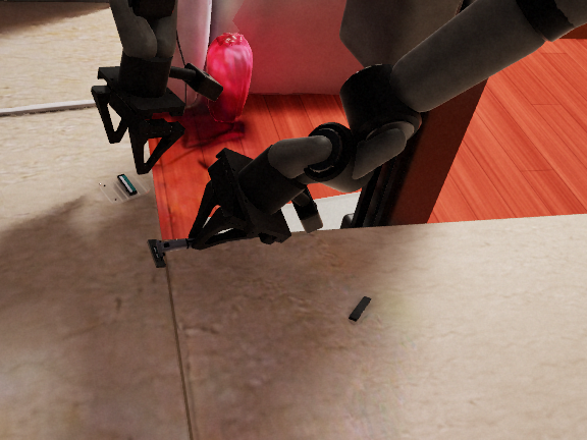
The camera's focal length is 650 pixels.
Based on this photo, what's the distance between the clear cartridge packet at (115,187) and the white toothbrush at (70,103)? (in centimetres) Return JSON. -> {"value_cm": 19.4}
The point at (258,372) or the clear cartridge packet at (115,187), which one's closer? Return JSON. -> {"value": "point at (258,372)"}
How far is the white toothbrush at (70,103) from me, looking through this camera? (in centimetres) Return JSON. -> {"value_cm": 95.6}
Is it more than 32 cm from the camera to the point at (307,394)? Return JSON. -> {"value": true}
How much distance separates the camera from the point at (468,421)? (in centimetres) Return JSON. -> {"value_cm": 68.6}
